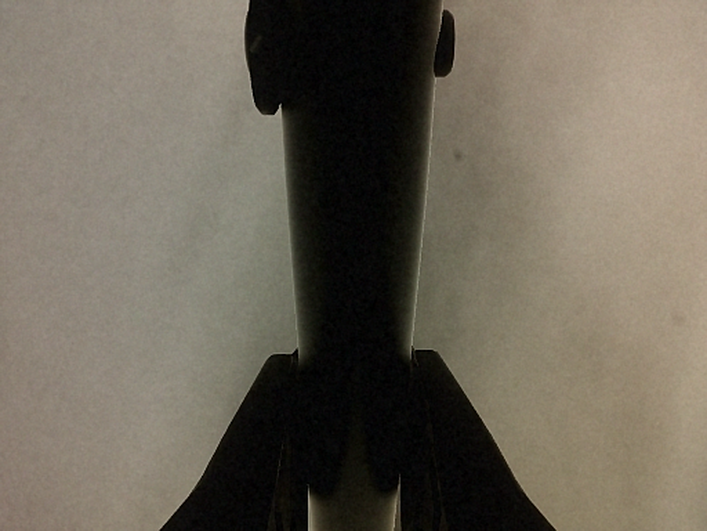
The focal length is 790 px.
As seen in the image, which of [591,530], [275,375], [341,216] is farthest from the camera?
[591,530]

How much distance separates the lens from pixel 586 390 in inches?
7.54

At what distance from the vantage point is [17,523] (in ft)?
0.61

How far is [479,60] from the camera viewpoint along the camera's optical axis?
20.5 centimetres

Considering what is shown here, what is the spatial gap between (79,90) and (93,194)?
28mm

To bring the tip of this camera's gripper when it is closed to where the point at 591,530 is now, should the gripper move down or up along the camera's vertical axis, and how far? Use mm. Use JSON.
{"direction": "down", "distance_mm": 45}

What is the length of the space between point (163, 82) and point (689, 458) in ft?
0.53

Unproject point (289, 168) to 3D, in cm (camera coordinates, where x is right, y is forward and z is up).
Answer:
(-0.5, 6.8, 0.8)

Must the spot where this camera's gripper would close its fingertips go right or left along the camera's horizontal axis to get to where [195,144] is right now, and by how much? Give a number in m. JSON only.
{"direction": "left", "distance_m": 0.040}

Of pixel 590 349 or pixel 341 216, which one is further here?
pixel 590 349

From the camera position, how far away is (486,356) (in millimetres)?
193

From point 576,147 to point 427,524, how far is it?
0.14 m

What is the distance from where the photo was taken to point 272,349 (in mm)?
193

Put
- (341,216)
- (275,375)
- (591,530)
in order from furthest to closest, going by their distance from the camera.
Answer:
(591,530) > (275,375) > (341,216)

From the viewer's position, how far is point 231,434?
3.42 inches

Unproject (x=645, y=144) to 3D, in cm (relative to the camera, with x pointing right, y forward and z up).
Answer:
(7.4, 20.1, 3.1)

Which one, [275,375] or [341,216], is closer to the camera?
[341,216]

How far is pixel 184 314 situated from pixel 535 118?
0.10 meters

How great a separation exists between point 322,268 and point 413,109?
1.9 centimetres

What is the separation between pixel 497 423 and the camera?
7.49 inches

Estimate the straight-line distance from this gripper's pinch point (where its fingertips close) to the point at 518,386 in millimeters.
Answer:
90

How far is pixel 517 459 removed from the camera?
0.19m

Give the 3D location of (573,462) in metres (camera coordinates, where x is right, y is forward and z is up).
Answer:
(0.053, 0.189, -0.047)

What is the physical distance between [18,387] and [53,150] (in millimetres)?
60

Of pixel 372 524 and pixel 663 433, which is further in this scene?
pixel 663 433

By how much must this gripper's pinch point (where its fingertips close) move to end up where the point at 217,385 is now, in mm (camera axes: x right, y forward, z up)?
(-33, 80, -12)

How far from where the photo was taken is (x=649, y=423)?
0.624 feet
